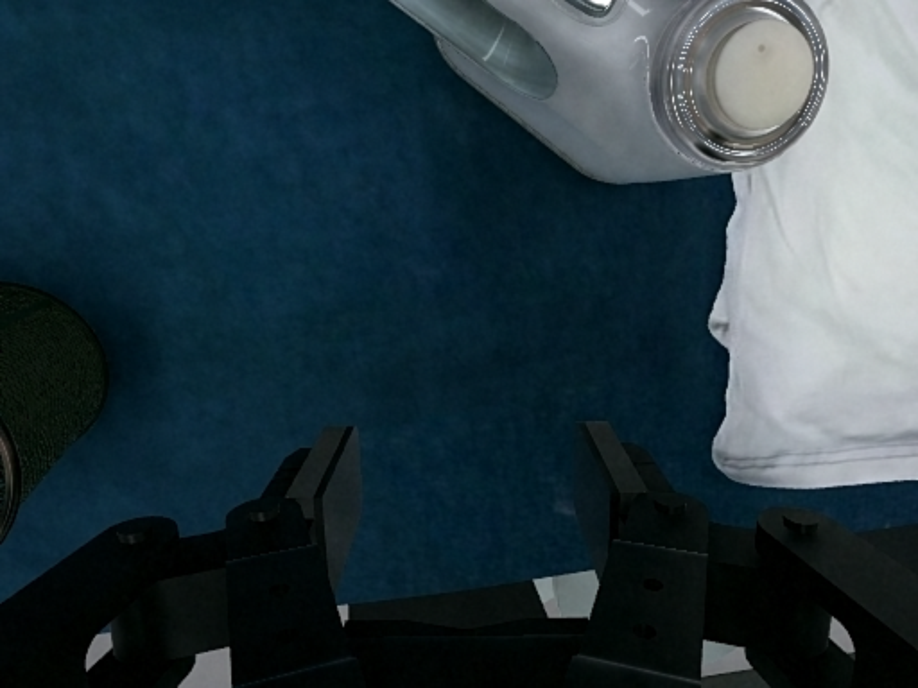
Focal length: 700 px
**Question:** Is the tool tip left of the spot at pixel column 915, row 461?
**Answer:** yes

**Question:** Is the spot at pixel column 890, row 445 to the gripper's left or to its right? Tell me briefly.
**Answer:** Should be right.

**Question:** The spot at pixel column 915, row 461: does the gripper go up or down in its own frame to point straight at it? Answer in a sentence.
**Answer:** In gripper coordinates, pointing straight at the spot at pixel column 915, row 461 requires the gripper to move down.

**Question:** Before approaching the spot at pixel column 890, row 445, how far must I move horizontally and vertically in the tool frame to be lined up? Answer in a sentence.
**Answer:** You'd move 23.1 centimeters to the right and 8.4 centimeters down.

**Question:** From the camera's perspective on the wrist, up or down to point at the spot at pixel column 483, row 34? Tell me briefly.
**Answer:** Direction: up.

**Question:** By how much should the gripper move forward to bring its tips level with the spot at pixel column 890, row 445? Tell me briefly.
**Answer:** 21.3 centimeters or so.

